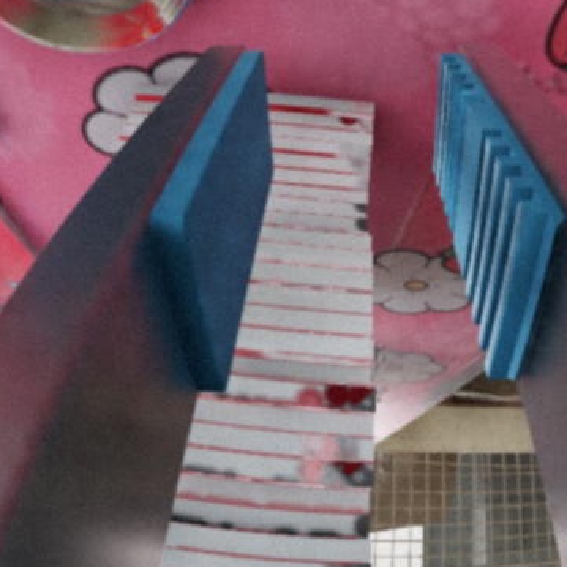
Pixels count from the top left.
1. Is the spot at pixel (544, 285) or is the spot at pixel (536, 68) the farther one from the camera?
the spot at pixel (536, 68)
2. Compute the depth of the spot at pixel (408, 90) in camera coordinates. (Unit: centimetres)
approx. 16.4 cm
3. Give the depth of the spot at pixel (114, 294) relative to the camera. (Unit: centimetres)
approx. 3.5 cm
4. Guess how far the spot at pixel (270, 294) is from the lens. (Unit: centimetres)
approx. 12.9 cm
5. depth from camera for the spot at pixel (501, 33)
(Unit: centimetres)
approx. 13.8 cm
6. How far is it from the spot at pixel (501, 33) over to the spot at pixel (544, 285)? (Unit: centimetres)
approx. 12.8 cm
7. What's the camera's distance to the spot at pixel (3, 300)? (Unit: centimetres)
approx. 37.1 cm
